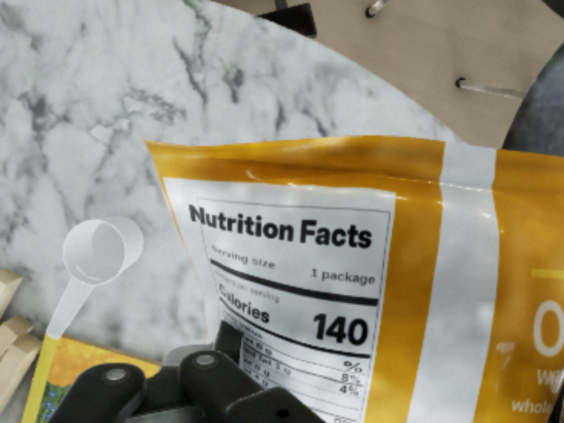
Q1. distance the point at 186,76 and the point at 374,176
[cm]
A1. About 30.2 centimetres.

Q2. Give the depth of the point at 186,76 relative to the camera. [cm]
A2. About 39.0 centimetres.

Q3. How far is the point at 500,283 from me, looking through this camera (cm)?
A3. About 11.2 centimetres.

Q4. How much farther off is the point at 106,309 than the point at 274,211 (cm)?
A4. About 28.7 centimetres.

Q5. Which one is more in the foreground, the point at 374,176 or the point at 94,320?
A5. The point at 374,176.

